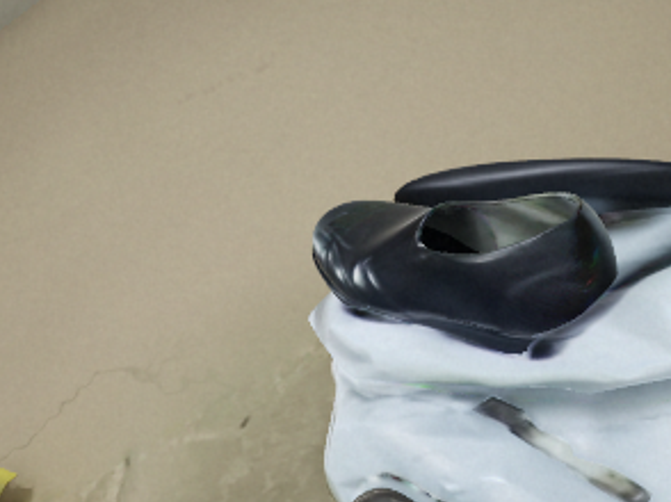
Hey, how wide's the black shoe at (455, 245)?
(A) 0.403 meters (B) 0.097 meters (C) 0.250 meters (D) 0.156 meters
B
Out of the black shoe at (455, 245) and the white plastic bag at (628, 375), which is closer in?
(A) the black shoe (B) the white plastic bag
B
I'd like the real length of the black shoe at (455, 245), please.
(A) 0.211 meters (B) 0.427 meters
A
